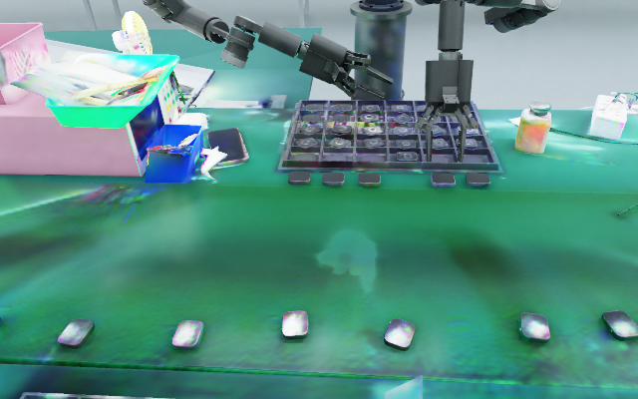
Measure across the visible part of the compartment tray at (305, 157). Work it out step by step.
True size ≈ 48.2 cm
Edges: (287, 135), (489, 136)
Apparent size = √((489 - 287)² + (136 - 135)²) = 202 px
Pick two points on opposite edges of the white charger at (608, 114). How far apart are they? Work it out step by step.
True size ≈ 8.4 cm
Edges: (592, 113), (626, 117)
Apparent size = √((626 - 592)² + (117 - 113)²) = 34 px
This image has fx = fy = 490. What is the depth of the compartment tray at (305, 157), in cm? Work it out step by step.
Distance = focal length · true size / apparent size = 490 · 48.2 / 202 = 116.9 cm
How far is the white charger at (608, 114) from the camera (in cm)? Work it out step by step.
Distance = focal length · true size / apparent size = 490 · 8.4 / 34 = 121.1 cm
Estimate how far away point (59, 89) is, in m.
0.997
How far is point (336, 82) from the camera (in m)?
1.117
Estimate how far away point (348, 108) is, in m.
1.311
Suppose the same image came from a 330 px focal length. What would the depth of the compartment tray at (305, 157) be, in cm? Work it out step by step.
Distance = focal length · true size / apparent size = 330 · 48.2 / 202 = 78.7 cm
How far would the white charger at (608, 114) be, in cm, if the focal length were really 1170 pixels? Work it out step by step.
Distance = focal length · true size / apparent size = 1170 · 8.4 / 34 = 289.1 cm
